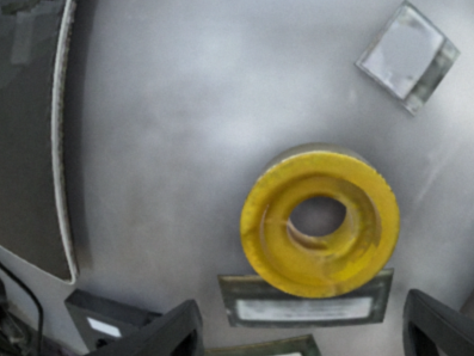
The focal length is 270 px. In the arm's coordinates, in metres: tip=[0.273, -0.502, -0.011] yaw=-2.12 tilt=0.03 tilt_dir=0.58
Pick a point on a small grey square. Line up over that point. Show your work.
Small grey square: at (412, 78)
Going straight down, the gripper lands at: (301, 303)
Gap right in the picture ≈ 0.037 m
Gap up in the picture ≈ 0.079 m
Picture right, in the arm's axes = (cos(yaw), sin(yaw)) = (cos(-2.12), sin(-2.12)) = (-0.522, -0.853)
Picture up, in the arm's axes = (-sin(yaw), cos(yaw)) = (0.853, -0.522)
Move = gap right * picture right + gap up * picture up = 0.037 * (-0.522, -0.853) + 0.079 * (0.853, -0.522) = (0.048, -0.073) m
Goal = tip + move = (0.273, -0.502) + (0.048, -0.073) = (0.321, -0.575) m
Length of the move = sqrt(0.048^2 + (-0.073)^2) = 0.087 m
Lined up before the move (within 0.02 m)? 0.087 >= 0.02, so no
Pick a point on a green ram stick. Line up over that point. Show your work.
Green ram stick: at (305, 348)
Going straight down, the gripper lands at: (301, 303)
Gap right in the picture ≈ 0.002 m
Gap up in the picture ≈ -0.029 m
Picture right, in the arm's axes = (cos(yaw), sin(yaw)) = (cos(-2.12), sin(-2.12)) = (-0.522, -0.853)
Picture up, in the arm's axes = (-sin(yaw), cos(yaw)) = (0.853, -0.522)
Move = gap right * picture right + gap up * picture up = 0.002 * (-0.522, -0.853) + (-0.029) * (0.853, -0.522) = (-0.026, 0.013) m
Goal = tip + move = (0.273, -0.502) + (-0.026, 0.013) = (0.247, -0.489) m
Length of the move = sqrt((-0.026)^2 + 0.013^2) = 0.029 m
Lined up before the move (within 0.02 m)? 0.029 >= 0.02, so no
